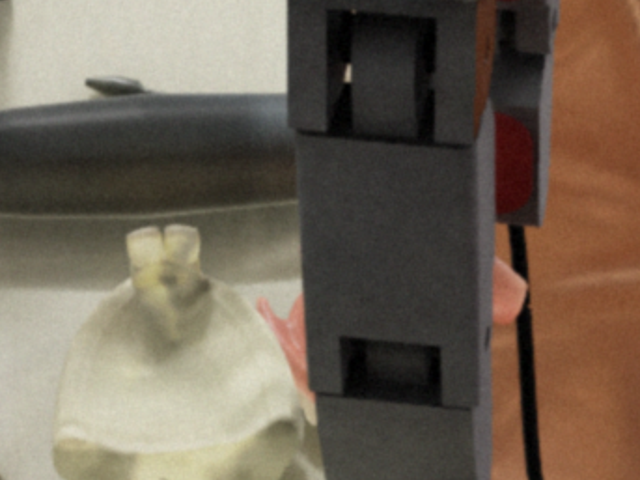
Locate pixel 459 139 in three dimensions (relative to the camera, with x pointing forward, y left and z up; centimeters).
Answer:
(67.3, -2.7, 2.0)

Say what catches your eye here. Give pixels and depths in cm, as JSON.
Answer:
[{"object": "cream plaster dental cast", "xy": [219, 419], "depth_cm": 77.9}, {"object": "grey rotary handpiece", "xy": [174, 131], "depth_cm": 84.4}]

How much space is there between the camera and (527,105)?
2.643ft

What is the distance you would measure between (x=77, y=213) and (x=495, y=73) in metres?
0.12

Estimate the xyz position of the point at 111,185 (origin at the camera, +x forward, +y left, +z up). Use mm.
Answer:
(844, 51, 13)

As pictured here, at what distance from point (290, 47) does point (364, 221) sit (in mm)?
45

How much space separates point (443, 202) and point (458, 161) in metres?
0.01

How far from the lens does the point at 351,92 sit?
2.217 ft

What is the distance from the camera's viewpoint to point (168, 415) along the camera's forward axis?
0.78 meters

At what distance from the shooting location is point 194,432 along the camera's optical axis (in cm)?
77.8

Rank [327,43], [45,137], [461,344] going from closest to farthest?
1. [327,43]
2. [461,344]
3. [45,137]

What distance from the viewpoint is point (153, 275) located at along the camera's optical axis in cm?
80.3

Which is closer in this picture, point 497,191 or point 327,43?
point 327,43

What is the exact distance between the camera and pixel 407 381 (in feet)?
2.41

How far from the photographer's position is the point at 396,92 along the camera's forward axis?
67.4 centimetres

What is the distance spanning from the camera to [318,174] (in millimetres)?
689

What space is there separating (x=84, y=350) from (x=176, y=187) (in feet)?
0.23

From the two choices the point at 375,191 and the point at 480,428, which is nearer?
the point at 375,191
